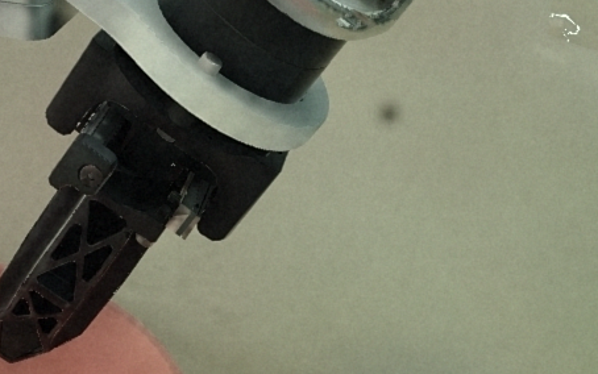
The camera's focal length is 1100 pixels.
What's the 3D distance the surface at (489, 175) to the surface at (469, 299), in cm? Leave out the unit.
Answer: 8.3
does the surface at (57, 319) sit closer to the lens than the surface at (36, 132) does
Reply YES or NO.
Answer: YES
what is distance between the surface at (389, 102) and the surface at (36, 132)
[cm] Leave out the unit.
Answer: 17.4
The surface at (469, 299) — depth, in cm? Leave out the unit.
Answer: 45.4
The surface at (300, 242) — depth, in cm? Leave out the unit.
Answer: 45.8
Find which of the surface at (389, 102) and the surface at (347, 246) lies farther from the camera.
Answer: surface at (389, 102)
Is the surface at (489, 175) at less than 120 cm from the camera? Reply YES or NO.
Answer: YES
